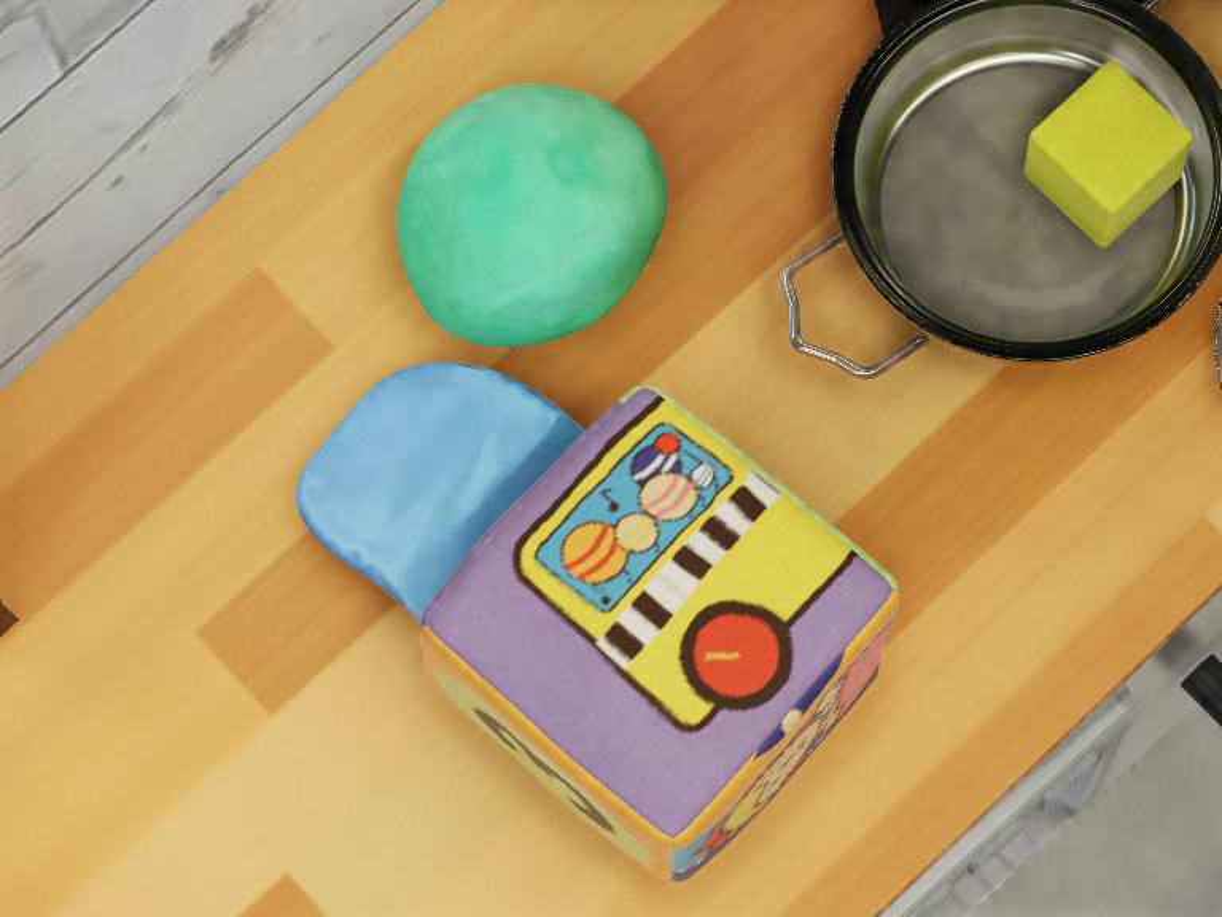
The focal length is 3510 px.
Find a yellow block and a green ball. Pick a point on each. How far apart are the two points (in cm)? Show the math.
Yellow block: pixel (1125, 163), depth: about 86.2 cm
Green ball: pixel (565, 223), depth: about 84.3 cm
Gap in the image plane: about 13.8 cm
Depth gap = 86.2 - 84.3 = 1.9 cm
Distance = sqrt(gap in the image plane^2 + depth gap^2) = sqrt(13.8^2 + 1.9^2) = 13.9 cm
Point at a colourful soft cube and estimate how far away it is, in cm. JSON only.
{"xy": [599, 542], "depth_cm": 79.1}
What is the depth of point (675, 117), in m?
0.905
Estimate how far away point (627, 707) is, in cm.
78.3
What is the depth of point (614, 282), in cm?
86.0
